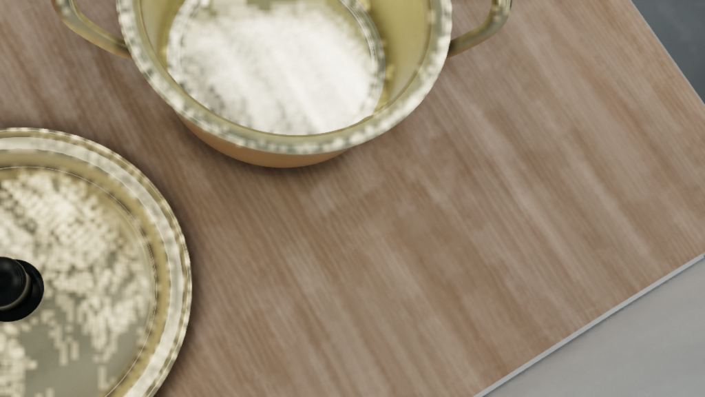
the point at (x=339, y=36) observed depth - 17.3 inches
depth at the point at (x=295, y=76) - 16.8 inches
the point at (x=152, y=214) depth value - 15.1 inches
camera range to the point at (x=302, y=337) - 15.2 inches
the point at (x=637, y=213) observed depth - 17.4 inches
